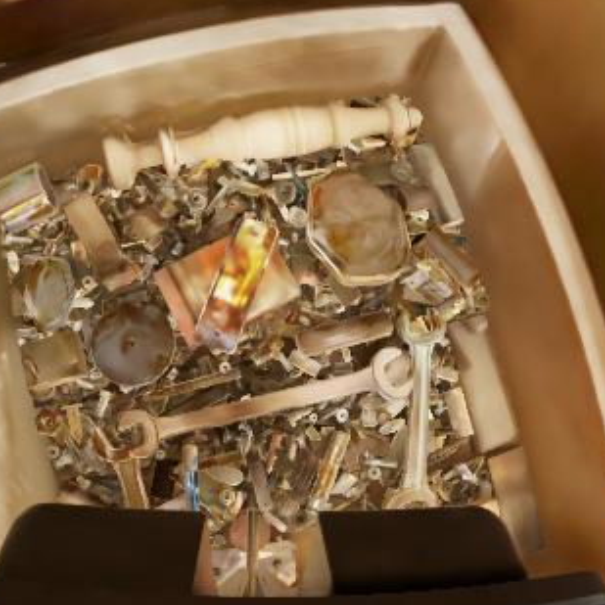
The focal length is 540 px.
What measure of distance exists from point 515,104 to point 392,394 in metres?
0.162

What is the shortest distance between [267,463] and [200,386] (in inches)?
2.06

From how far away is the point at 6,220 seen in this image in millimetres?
251

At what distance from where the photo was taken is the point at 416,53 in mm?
282

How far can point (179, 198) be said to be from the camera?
299mm

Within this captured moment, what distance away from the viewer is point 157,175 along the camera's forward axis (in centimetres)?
28.6

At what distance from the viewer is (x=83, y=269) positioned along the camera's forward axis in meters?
0.274

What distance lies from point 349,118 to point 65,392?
212mm

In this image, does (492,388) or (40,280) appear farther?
(492,388)

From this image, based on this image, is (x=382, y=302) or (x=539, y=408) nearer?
(x=539, y=408)

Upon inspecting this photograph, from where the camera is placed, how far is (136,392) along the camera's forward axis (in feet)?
0.885

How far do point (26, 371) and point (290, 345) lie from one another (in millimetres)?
139

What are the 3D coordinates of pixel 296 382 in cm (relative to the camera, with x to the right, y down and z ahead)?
(-0.3, 4.2, 28.2)

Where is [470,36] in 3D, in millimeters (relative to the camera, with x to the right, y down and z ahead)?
(92, -145, 260)

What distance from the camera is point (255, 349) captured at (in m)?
0.290

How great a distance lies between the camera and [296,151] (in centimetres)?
28.0
